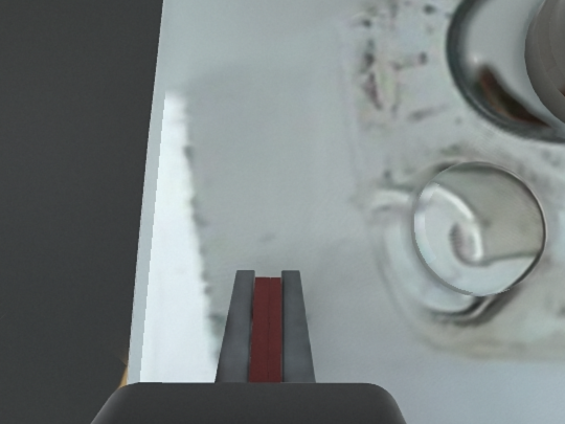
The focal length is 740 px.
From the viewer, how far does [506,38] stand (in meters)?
0.177

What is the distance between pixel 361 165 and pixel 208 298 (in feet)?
0.154

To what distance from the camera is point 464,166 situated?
0.165 metres

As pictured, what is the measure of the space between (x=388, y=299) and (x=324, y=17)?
6.9 cm

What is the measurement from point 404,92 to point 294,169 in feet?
0.104

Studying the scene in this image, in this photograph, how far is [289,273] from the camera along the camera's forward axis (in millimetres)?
138

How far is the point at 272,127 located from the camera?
0.174 m

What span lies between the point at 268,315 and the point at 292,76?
69 mm

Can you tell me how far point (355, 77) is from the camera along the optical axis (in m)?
0.174

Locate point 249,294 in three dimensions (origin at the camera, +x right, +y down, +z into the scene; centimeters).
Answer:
(-0.6, 1.5, 13.2)

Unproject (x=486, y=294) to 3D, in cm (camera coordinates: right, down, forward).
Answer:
(4.5, 1.8, 16.3)

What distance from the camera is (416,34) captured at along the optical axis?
17.6 centimetres

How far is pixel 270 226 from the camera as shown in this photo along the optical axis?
16.9 cm

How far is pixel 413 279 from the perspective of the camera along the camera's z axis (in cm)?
16.5

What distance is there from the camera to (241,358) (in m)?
0.116

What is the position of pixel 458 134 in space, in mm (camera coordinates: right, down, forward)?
(41, -18, 172)

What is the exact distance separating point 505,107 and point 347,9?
0.044 meters

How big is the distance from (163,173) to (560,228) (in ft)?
0.309
